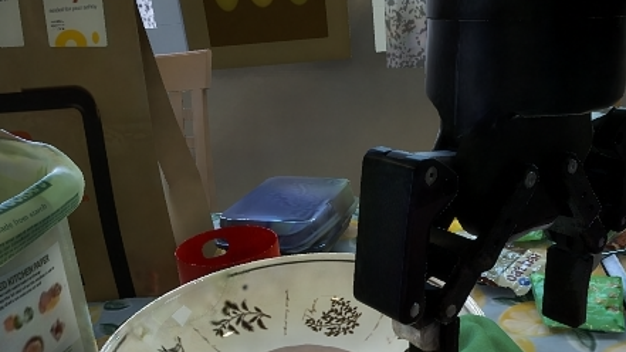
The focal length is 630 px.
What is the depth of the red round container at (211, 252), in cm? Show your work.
Physical size ≈ 12.0 cm
Opposite edges: (177, 263), (275, 234)
Apparent size = sqrt((275 - 177)^2 + (263 - 234)^2) = 102 px
Depth = focal length * physical size / apparent size = 630 * 12.0 / 102 = 74.1 cm
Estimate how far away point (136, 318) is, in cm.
58.0
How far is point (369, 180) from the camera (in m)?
0.218
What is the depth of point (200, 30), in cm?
181.8
